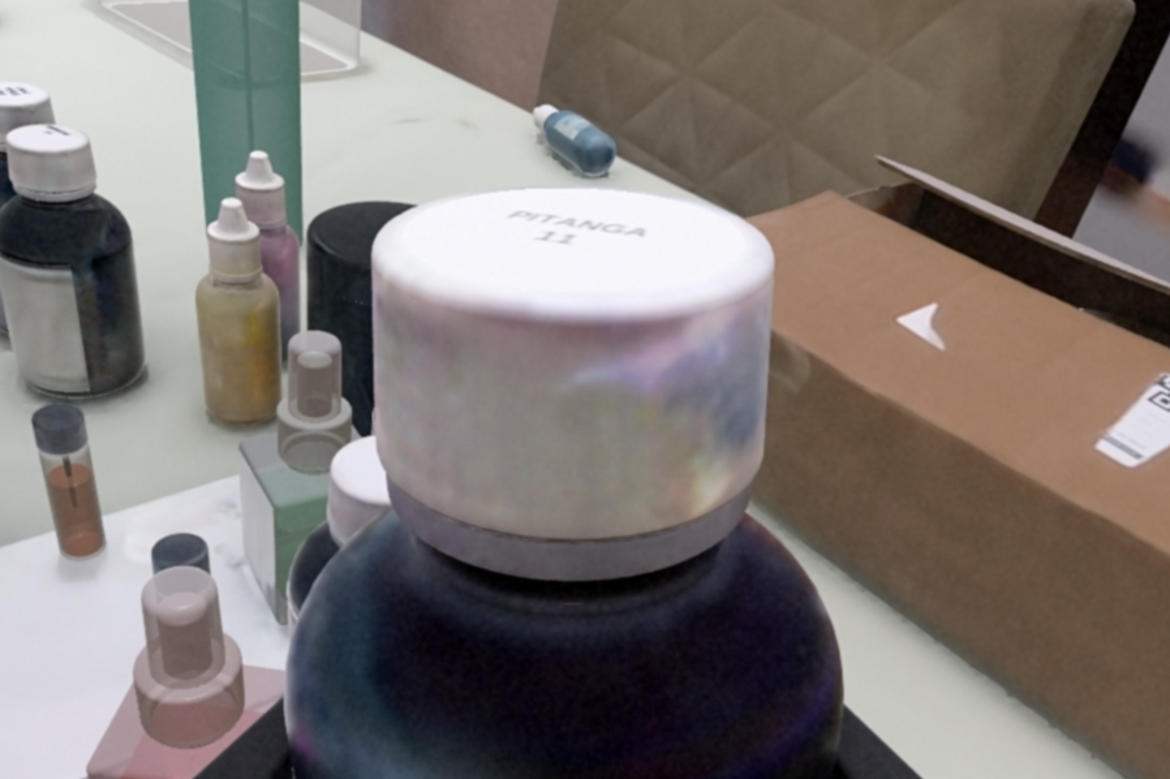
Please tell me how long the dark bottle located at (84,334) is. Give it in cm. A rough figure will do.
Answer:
I'd put the dark bottle located at (84,334) at 8 centimetres.
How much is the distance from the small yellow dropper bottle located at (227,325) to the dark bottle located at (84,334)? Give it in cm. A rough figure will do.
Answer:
roughly 6 centimetres
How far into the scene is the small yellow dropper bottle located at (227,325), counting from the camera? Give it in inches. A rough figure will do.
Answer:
I'd estimate 15 inches.
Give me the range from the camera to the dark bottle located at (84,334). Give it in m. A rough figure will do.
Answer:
0.38 metres from the camera.
